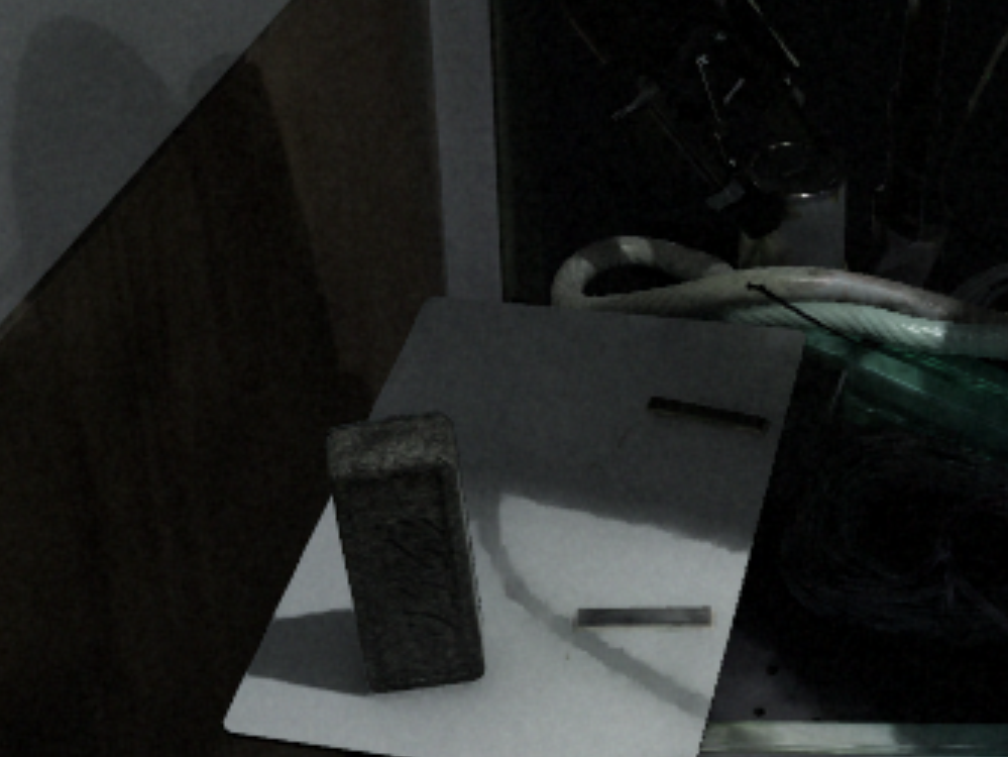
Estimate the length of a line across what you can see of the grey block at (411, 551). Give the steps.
Actual size: about 5.1 cm
Opposite edges: (345, 561), (472, 542)
Size in the image = sqrt((472 - 345)^2 + (561 - 542)^2) = 128 px
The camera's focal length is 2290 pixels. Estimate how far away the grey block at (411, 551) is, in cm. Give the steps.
Depth = focal length * actual size / size in the image = 2290 * 5.1 / 128 = 91.2 cm
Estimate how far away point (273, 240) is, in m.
1.661
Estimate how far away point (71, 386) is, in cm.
141.2
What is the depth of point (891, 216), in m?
1.274
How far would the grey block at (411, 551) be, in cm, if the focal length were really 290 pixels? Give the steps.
Depth = focal length * actual size / size in the image = 290 * 5.1 / 128 = 11.6 cm
